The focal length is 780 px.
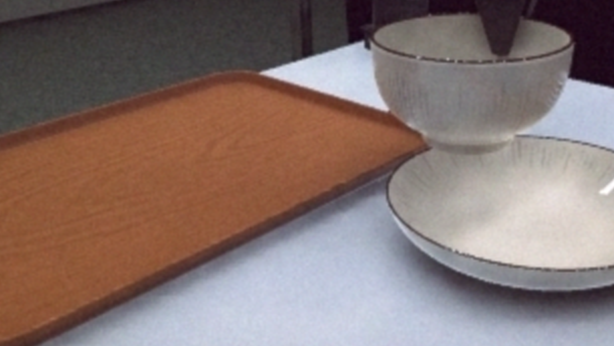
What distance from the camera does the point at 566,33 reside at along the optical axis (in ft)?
1.451

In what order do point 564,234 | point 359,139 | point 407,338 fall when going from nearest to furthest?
point 407,338
point 564,234
point 359,139

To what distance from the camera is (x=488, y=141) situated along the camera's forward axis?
435mm

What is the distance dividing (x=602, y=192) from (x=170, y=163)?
31.0 cm

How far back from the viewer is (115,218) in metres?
0.517

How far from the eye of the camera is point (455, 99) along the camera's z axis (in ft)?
1.329

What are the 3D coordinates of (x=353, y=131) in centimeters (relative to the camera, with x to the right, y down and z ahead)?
(3.8, -3.4, 63.7)

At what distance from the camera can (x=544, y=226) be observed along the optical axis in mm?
474

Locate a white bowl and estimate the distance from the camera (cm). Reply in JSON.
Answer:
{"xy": [474, 97], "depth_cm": 40.2}

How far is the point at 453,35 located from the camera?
501mm

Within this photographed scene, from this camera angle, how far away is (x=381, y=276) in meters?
0.446

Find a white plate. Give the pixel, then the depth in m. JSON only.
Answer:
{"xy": [608, 230], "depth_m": 0.464}

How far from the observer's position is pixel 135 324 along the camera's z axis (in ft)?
1.367

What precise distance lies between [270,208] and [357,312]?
126mm

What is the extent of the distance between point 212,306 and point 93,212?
140 mm

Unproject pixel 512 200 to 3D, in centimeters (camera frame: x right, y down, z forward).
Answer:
(13.5, 1.8, 50.7)

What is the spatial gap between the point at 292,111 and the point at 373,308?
299 millimetres

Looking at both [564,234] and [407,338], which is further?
[564,234]
